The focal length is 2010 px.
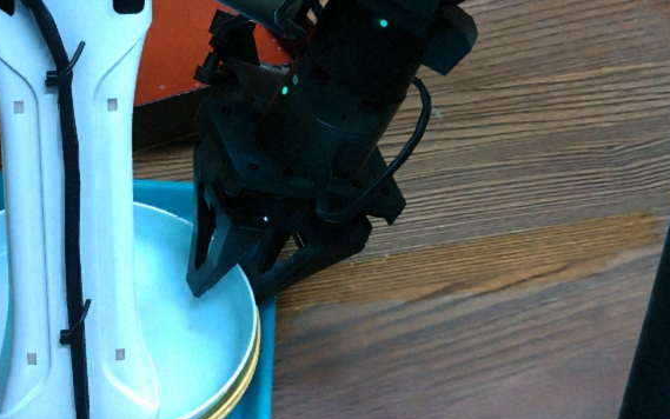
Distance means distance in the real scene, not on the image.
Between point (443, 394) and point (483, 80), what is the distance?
0.275m

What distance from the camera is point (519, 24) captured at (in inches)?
52.41

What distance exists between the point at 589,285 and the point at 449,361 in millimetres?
106

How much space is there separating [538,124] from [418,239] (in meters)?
0.136

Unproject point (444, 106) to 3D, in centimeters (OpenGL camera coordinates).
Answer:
(6.9, 6.5, -126.2)

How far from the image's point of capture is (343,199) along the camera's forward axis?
1.005 metres

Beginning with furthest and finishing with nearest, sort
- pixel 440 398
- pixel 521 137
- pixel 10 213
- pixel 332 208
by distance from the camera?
pixel 521 137 > pixel 440 398 > pixel 332 208 > pixel 10 213

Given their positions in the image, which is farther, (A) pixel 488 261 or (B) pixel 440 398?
(A) pixel 488 261

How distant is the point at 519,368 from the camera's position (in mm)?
1100

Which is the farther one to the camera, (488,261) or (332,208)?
(488,261)

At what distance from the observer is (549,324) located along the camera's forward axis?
1.127 metres

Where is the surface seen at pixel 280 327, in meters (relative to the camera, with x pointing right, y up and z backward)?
(-0.030, -0.065, -1.111)

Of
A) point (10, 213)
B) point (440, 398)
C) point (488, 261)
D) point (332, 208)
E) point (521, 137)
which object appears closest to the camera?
point (10, 213)

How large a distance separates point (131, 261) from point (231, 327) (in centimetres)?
31.7

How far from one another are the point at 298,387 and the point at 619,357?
0.181 meters

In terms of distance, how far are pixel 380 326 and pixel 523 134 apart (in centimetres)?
19.5

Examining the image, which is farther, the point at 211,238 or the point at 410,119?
the point at 410,119

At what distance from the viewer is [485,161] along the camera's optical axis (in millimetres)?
1226

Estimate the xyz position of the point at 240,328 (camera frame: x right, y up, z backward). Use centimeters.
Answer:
(-5.0, -6.4, -106.8)

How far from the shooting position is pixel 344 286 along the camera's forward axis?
1.138 metres

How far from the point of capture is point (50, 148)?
28.71 inches

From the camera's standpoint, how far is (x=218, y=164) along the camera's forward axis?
0.993 metres

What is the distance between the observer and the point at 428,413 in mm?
1071
